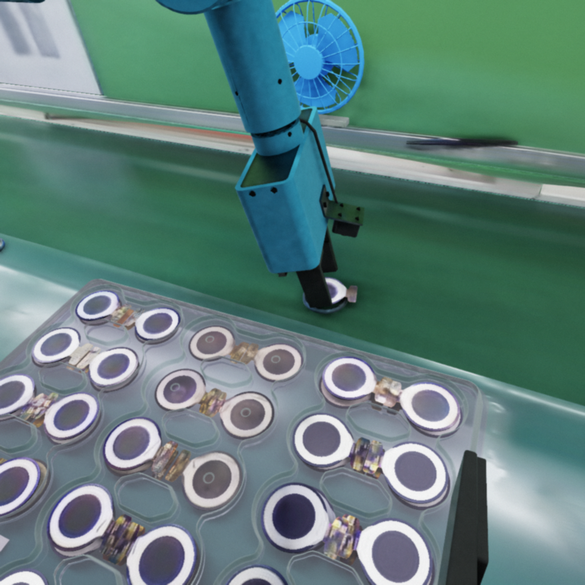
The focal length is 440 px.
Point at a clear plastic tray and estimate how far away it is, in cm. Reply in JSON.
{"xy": [248, 372], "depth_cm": 37.4}
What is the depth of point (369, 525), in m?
0.282
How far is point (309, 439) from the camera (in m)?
0.328
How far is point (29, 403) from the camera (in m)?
0.371
